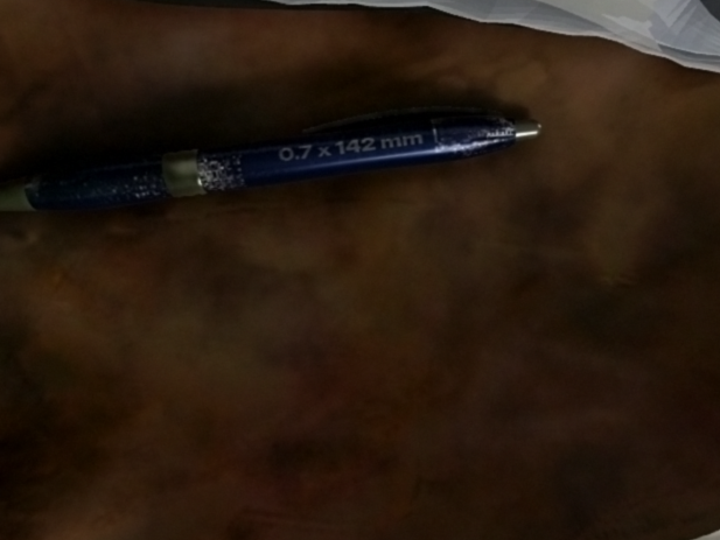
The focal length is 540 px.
1. Estimate the distance between the camera and the blue pen seen at 281,160. Give it in inches. Round it.
5 inches
2. Judging from the image, how far is the blue pen seen at 281,160 from point 85,32 in inches? Round it.
2 inches
3. how far away is point 186,519 from point 123,145
Give it in inches. Round it.
4 inches
4. Give the depth of point 375,537 relative to the camera. Give it in inches. Round it.
5 inches
5. Would you say point 123,145 or point 285,531 is farther from the camera?
point 123,145
6. Compute the depth of point 170,124 in camera coordinates. Give it in inches. Round it.
6 inches
7. How far is point 598,63 from me, looking through this camera in inches? Round it.
5 inches
8. Tell me how far it is between point 285,531 and point 170,124. Give it in inches. Round it.
4 inches
